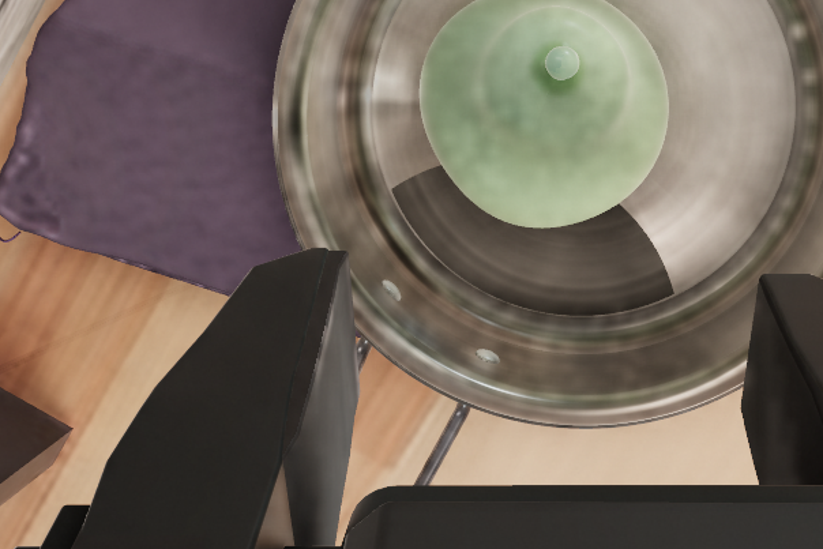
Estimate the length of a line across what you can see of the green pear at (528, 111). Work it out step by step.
Physical span ≈ 3.9 cm
Edges: (437, 157), (654, 49)
Span in pixels = √((654 - 437)² + (157 - 49)²) = 242 px
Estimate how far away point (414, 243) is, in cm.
19.0
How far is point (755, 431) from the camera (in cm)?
11.9
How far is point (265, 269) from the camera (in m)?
0.114
